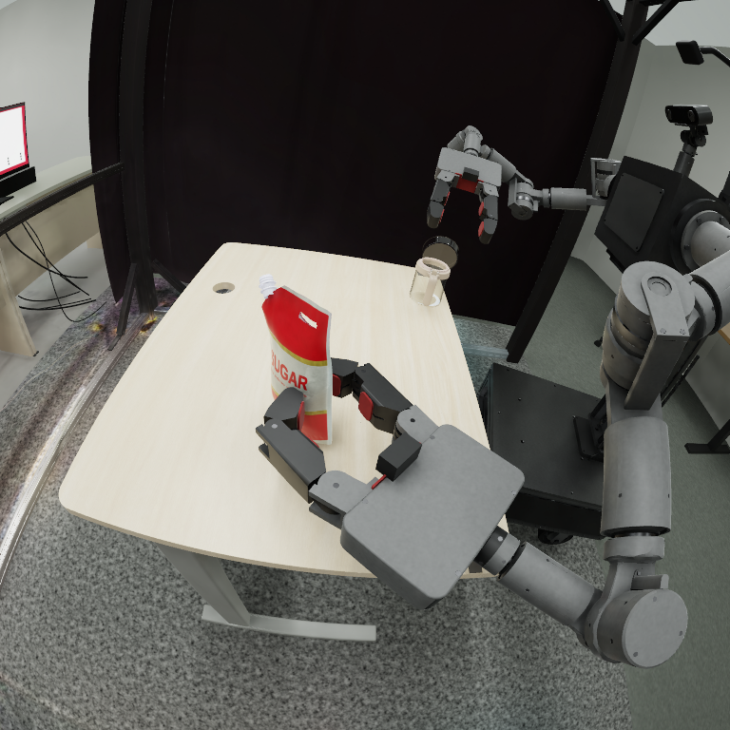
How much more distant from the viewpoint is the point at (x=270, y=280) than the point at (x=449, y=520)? approx. 4.3 inches
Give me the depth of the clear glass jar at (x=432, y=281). approx. 29.5 inches
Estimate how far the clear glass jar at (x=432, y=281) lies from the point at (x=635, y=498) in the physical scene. approx. 23.2 inches
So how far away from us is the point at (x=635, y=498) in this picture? approx. 9.6 inches
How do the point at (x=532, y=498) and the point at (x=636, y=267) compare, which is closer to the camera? the point at (x=636, y=267)
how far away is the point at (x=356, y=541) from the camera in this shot approx. 11.3 inches
